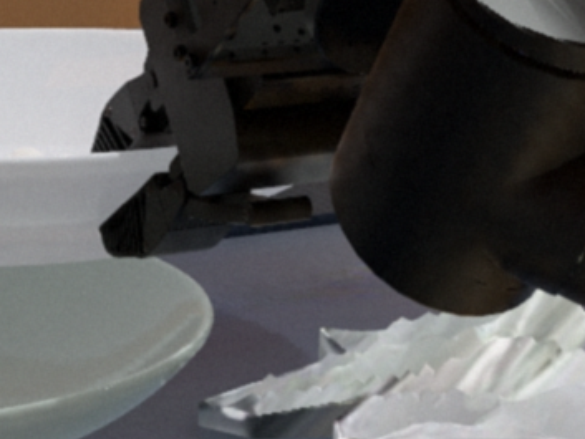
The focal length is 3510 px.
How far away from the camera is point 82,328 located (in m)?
1.445

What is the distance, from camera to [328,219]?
5.711ft

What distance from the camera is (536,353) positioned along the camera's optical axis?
141.6 cm

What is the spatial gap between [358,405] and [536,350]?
0.079m

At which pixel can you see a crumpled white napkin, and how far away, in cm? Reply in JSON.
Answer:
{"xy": [584, 395], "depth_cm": 139.0}

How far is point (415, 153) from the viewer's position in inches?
40.58

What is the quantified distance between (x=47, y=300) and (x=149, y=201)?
21.7 centimetres

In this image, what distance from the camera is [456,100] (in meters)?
1.010

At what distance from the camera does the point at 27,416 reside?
4.099 ft

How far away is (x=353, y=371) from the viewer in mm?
1432

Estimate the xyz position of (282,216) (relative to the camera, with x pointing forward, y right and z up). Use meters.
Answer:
(1.202, -0.003, 0.001)

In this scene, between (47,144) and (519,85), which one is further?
(47,144)

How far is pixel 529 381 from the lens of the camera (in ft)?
4.640

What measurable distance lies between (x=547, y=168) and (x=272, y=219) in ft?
0.647

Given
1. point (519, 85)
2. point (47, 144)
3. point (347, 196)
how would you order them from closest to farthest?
point (519, 85), point (347, 196), point (47, 144)

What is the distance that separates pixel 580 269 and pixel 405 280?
0.187 feet

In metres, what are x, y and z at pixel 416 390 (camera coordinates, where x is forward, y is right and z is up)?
(1.410, 0.050, -0.068)
